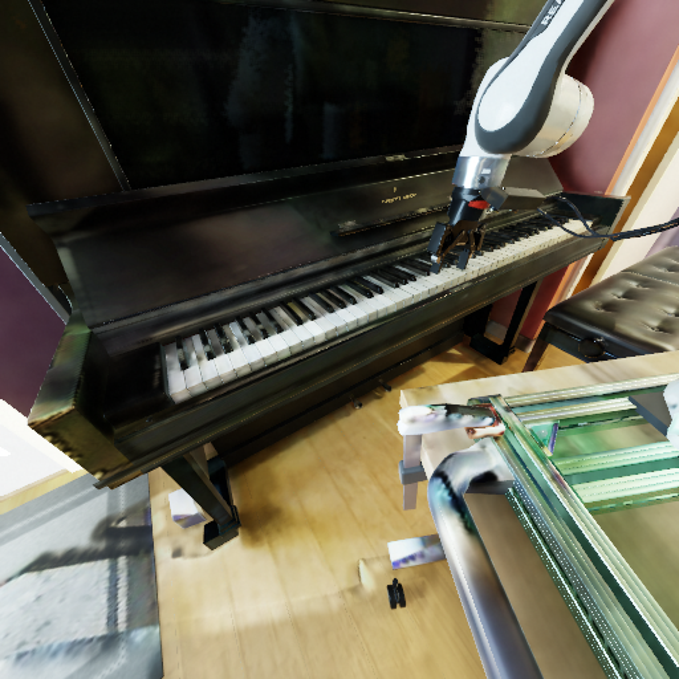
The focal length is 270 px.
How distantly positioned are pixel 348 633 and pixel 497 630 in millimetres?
801

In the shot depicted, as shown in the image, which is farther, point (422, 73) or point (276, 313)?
point (422, 73)

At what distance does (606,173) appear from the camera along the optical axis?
0.974 m

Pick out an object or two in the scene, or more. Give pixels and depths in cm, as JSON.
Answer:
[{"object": "piano", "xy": [195, 226], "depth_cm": 50.4}]

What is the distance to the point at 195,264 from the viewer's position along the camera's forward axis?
1.607 feet

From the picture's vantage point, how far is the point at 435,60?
2.095 ft

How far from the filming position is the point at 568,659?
182mm

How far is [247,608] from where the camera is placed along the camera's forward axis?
2.480 ft

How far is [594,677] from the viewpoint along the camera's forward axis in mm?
176

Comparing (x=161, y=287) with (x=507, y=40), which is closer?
(x=161, y=287)

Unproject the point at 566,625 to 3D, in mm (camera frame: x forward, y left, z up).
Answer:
(195, -165, -207)

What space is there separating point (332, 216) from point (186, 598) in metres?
1.126

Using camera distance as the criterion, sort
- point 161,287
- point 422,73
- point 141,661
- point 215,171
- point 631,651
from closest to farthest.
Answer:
1. point 631,651
2. point 161,287
3. point 215,171
4. point 422,73
5. point 141,661

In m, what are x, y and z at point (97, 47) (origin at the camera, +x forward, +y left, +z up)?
(0.385, 0.346, 0.418)

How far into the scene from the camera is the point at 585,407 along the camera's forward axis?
11.52 inches

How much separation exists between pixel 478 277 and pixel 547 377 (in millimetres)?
341

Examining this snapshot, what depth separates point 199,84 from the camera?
455 millimetres

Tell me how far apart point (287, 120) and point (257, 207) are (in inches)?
7.24
